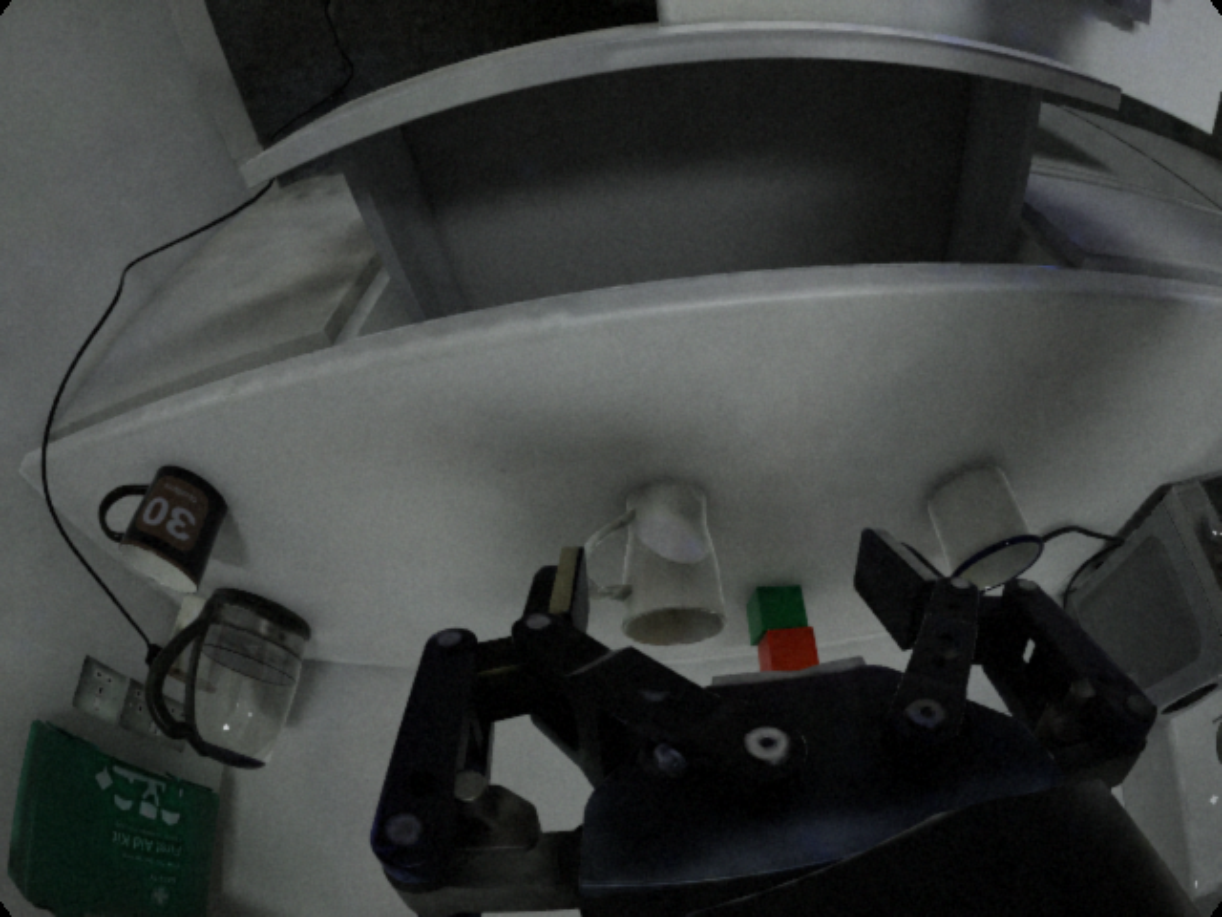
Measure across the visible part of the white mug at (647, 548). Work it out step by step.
Physical size ≈ 11.6 cm
Edge pixels: (637, 489), (664, 645)
Size in the image = sqrt((664 - 637)^2 + (645 - 489)^2) = 158 px
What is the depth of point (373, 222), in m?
0.346
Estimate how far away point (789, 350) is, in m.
0.284
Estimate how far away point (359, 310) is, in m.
0.391
